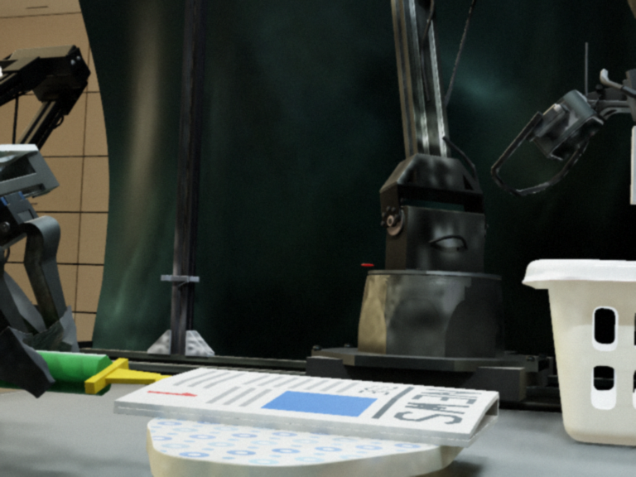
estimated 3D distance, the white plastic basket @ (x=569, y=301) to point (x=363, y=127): 54 centimeters
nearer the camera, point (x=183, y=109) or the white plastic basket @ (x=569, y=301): The white plastic basket @ (x=569, y=301)
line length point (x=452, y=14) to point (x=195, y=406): 85 centimeters
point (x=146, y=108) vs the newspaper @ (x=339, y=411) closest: The newspaper @ (x=339, y=411)
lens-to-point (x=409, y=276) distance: 86 centimeters
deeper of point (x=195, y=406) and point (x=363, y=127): Point (x=363, y=127)
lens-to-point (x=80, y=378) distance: 47 centimeters
